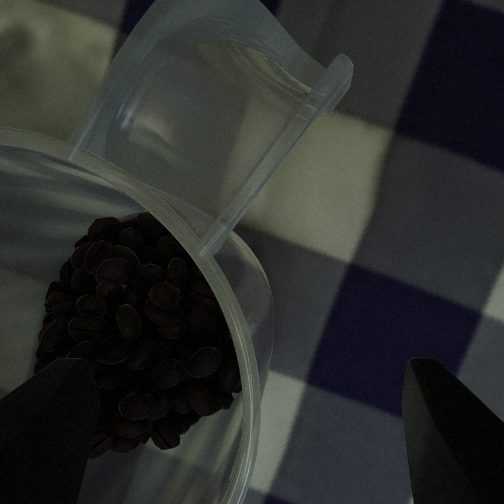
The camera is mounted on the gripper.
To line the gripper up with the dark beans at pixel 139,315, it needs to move 1.4 in to the left.
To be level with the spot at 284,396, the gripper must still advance 2.4 in.
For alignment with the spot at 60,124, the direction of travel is left.
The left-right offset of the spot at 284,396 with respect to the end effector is 0.1 in to the right.
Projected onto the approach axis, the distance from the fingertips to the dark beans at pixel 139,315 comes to 2.1 in.
